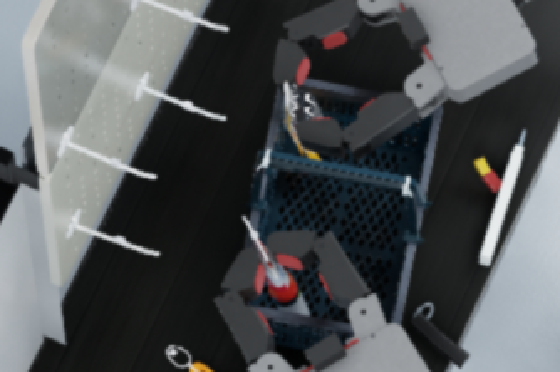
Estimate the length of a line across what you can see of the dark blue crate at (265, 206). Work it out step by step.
True size ≈ 19.7 cm
Edges: (251, 184), (422, 215)
Size in pixels = √((422 − 251)² + (215 − 184)²) = 174 px
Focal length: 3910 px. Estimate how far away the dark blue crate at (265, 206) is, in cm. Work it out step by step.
Depth = focal length × true size ÷ size in pixels = 3910 × 19.7 ÷ 174 = 442.7 cm
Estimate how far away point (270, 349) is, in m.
4.396
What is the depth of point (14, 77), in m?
5.428
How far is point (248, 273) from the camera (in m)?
4.413
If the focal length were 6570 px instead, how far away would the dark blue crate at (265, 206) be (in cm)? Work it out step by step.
Depth = focal length × true size ÷ size in pixels = 6570 × 19.7 ÷ 174 = 743.8 cm
